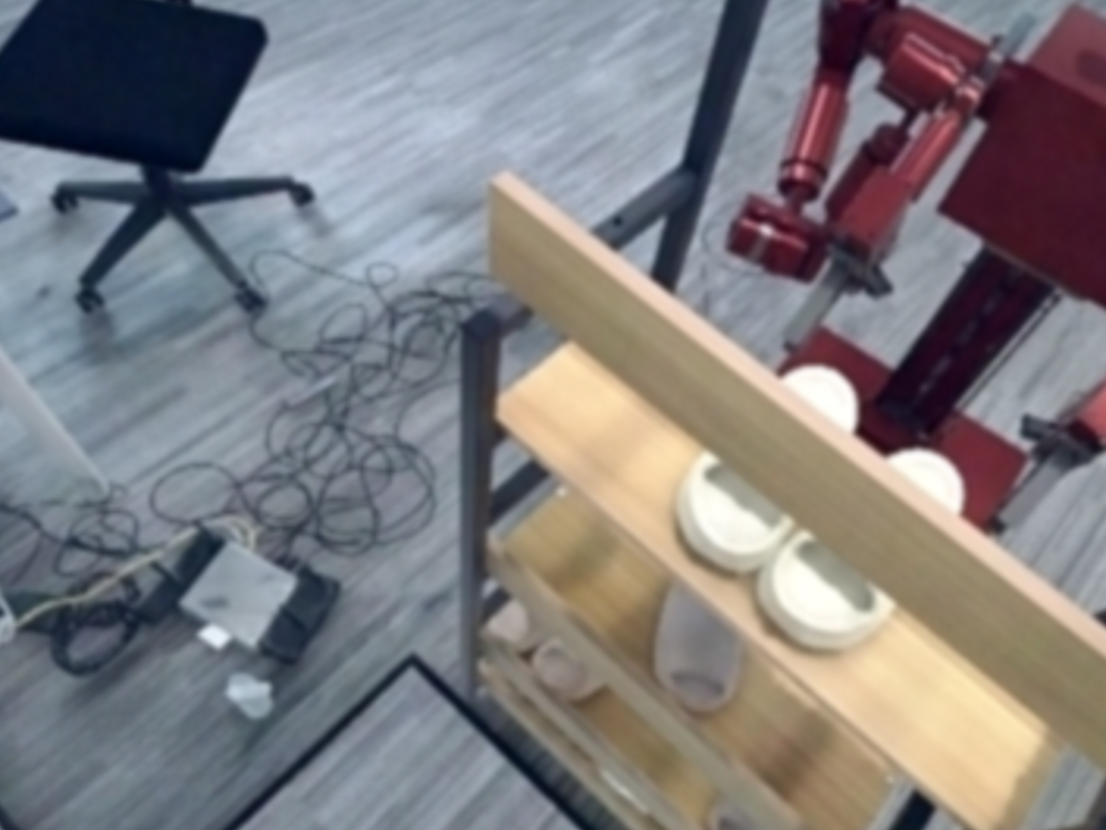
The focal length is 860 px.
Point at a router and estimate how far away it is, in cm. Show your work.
Location: (267, 621)
Endpoints: (210, 642), (243, 548)
Size in pixels = √((243 − 210)² + (642 − 548)²) = 100 px
Physical size ≈ 19.4 cm
Depth = focal length × physical size ÷ size in pixels = 860 × 19.4 ÷ 100 = 166.8 cm
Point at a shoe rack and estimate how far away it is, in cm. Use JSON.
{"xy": [828, 756], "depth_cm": 108.7}
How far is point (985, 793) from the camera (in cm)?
72.1
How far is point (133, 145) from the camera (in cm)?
166.0
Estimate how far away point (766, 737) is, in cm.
108.7
